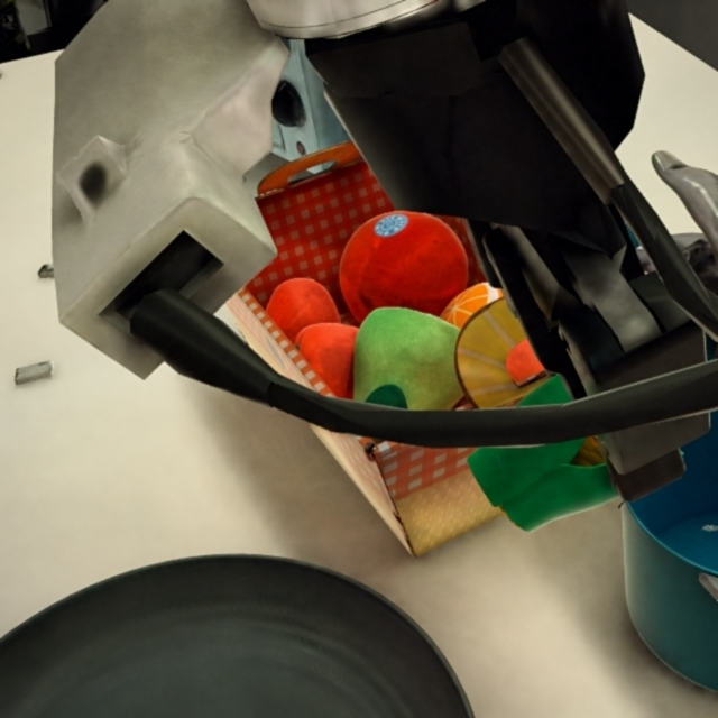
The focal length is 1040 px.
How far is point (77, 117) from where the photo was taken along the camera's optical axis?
0.240 m

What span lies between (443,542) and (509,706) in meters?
0.100

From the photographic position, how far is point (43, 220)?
902 millimetres

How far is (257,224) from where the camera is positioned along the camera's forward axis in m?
0.189

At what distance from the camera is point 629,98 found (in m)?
0.240

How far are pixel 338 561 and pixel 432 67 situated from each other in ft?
1.166

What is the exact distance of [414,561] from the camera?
524mm

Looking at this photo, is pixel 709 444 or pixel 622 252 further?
pixel 709 444

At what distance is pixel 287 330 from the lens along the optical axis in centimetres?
62.9

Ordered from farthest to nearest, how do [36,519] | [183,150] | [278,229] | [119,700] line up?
1. [278,229]
2. [36,519]
3. [119,700]
4. [183,150]

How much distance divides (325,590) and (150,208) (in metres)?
0.329

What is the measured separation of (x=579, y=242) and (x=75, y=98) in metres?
0.126

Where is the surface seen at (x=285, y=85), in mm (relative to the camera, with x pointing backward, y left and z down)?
(-788, 56, -208)

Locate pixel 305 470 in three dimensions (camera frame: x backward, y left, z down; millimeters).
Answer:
(-591, 30, 64)

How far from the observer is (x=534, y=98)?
0.655ft

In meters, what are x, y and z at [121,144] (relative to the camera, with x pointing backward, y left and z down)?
(-0.209, 0.048, -0.043)

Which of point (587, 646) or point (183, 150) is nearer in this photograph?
point (183, 150)

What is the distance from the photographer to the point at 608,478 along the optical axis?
12.69 inches

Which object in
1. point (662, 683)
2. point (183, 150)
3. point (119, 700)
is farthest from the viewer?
point (119, 700)

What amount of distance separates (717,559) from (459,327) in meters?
0.193

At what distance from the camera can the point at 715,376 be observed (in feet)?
0.429

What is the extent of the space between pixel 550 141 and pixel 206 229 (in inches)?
3.49
